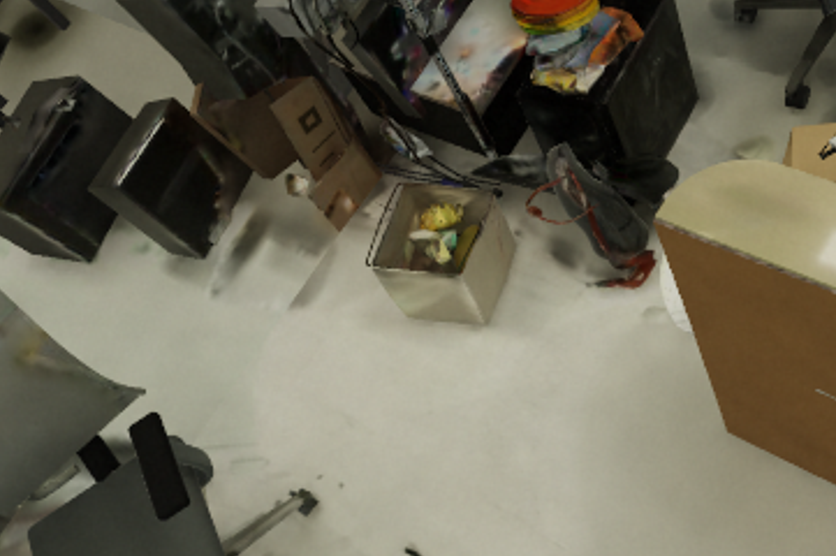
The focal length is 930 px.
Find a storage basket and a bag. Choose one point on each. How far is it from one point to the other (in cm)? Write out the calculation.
Storage basket: pixel (427, 302), depth ~ 260.3 cm
Bag: pixel (619, 239), depth ~ 242.0 cm
Offset across the image ~ 53.8 cm
Depth offset = 260.3 - 242.0 = 18.3 cm
Distance = sqrt(offset across the image**2 + depth offset**2) = sqrt(53.8**2 + 18.3**2) = 56.8 cm
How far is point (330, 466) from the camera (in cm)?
264.7
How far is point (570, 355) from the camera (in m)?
2.552
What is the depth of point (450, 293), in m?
2.515
